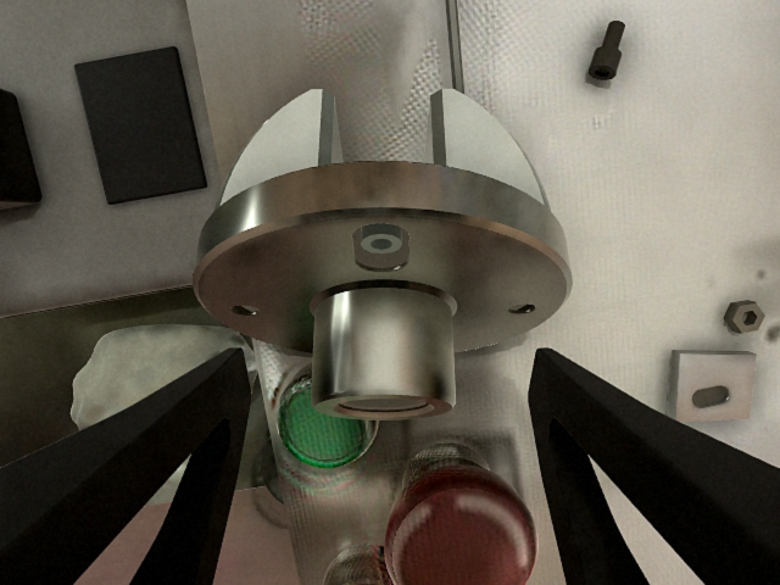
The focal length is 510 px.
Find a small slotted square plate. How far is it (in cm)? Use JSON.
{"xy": [694, 375], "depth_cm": 15.3}
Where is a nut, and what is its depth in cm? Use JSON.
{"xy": [751, 319], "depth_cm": 15.3}
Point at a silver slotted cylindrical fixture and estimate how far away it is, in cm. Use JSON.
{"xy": [435, 238], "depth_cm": 8.5}
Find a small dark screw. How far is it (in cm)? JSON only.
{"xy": [608, 51], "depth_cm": 13.8}
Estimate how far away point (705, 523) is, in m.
0.052
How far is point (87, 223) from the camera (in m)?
0.758
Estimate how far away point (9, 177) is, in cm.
68.8
